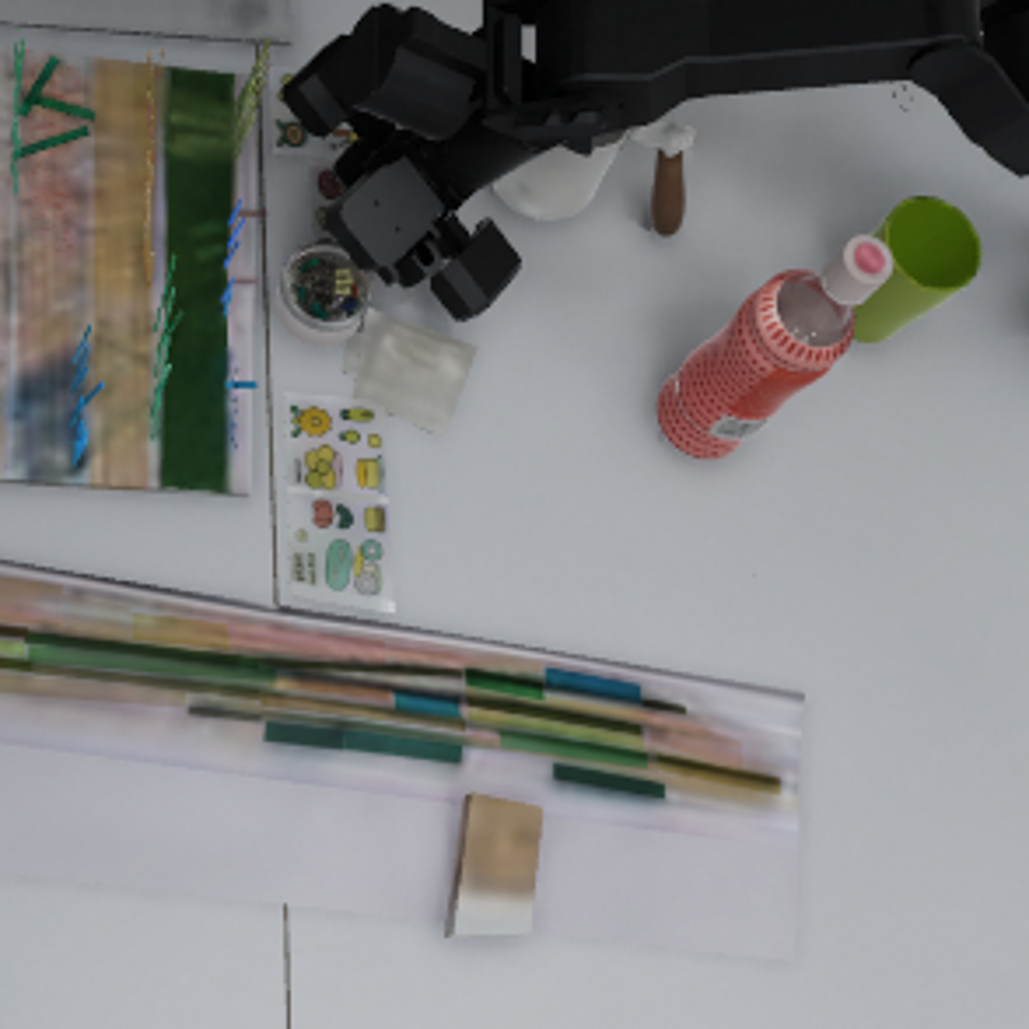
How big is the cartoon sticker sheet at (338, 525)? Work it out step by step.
True size: about 14.3 cm
Edge pixels: (332, 395), (342, 605)
Size in the image = sqrt((342 - 332)^2 + (605 - 395)^2) = 210 px
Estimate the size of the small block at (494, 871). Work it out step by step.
True size: about 8.6 cm
Edge pixels: (487, 937), (502, 798)
Size in the image = sqrt((502 - 487)^2 + (937 - 798)^2) = 140 px
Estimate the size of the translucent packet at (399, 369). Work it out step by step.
True size: about 8.5 cm
Edge pixels: (343, 349), (461, 392)
Size in the image = sqrt((461 - 343)^2 + (392 - 349)^2) = 126 px
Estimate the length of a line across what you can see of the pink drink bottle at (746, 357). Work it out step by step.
True size: about 5.8 cm
Edge pixels: (721, 332), (787, 398)
Size in the image = sqrt((787 - 721)^2 + (398 - 332)^2) = 93 px
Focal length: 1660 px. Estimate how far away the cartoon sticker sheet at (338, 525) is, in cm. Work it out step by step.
Depth = focal length * true size / size in the image = 1660 * 14.3 / 210 = 113.0 cm
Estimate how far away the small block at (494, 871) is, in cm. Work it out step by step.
Depth = focal length * true size / size in the image = 1660 * 8.6 / 140 = 102.0 cm
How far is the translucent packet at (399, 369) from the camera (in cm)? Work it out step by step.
Depth = focal length * true size / size in the image = 1660 * 8.5 / 126 = 112.0 cm
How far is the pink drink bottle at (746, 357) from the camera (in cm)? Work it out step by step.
Depth = focal length * true size / size in the image = 1660 * 5.8 / 93 = 103.5 cm
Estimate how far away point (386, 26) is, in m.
0.911
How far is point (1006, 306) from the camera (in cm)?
122.3
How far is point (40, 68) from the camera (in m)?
1.108
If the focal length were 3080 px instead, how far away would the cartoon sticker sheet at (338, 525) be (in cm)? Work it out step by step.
Depth = focal length * true size / size in the image = 3080 * 14.3 / 210 = 209.7 cm
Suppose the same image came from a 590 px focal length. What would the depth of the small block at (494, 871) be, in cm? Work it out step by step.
Depth = focal length * true size / size in the image = 590 * 8.6 / 140 = 36.2 cm
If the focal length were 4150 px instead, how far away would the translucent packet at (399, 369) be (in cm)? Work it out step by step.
Depth = focal length * true size / size in the image = 4150 * 8.5 / 126 = 280.0 cm
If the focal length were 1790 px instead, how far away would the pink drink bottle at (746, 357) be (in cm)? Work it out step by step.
Depth = focal length * true size / size in the image = 1790 * 5.8 / 93 = 111.6 cm
